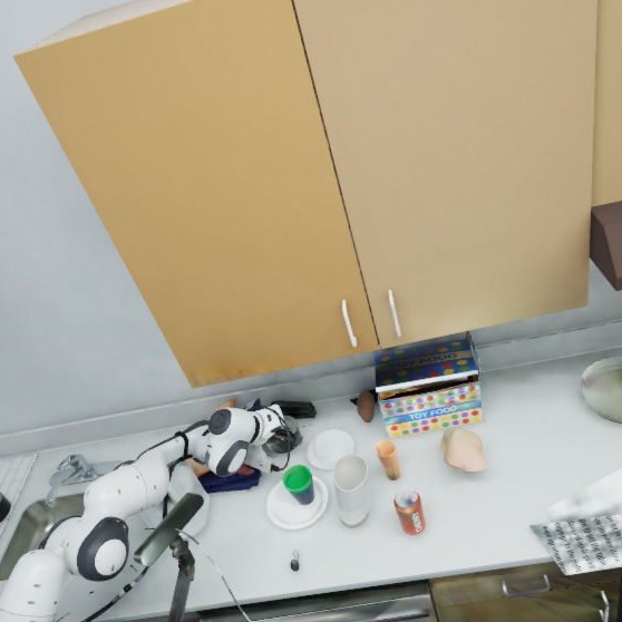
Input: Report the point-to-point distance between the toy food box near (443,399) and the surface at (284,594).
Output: 0.64 m
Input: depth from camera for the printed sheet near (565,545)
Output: 1.33 m
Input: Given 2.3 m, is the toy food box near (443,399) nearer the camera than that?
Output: yes
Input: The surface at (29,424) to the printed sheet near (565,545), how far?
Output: 1.68 m
